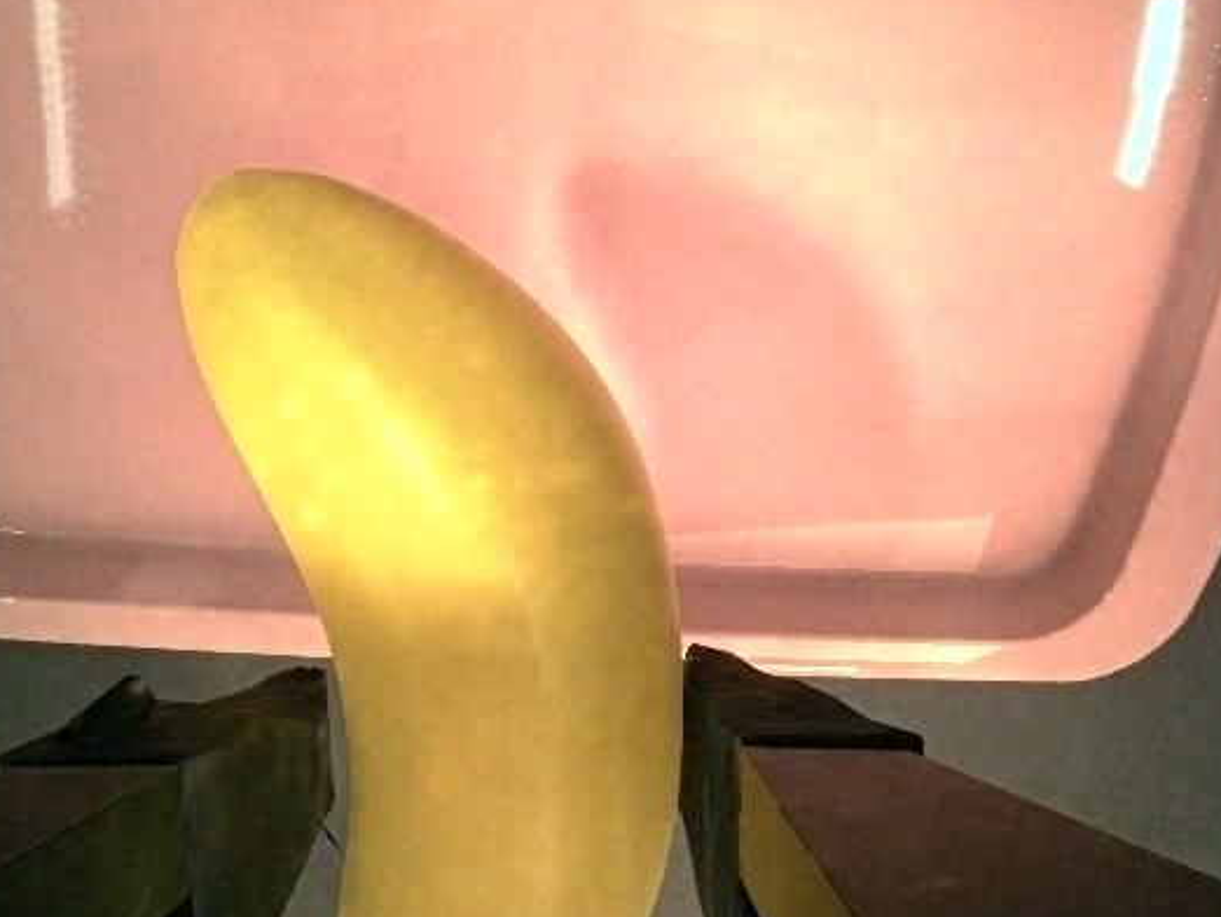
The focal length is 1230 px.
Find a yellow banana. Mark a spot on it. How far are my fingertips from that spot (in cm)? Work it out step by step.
Where the fingertips would meet: at (516, 699), depth ≈ 11.3 cm
Yellow banana: at (555, 777), depth ≈ 9.0 cm
Ahead = object depth - fingertip depth = 9.0 - 11.3 = -2.3 cm
Right of the fingertips ≈ 0.5 cm
Down from the fingertips ≈ 0.1 cm
Total distance = √(ahead² + right² + down²) = √((-2.3)² + 0.5² + 0.1²) = 2.4 cm
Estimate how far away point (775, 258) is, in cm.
15.4
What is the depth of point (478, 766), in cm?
8.9
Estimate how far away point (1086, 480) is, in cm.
16.7
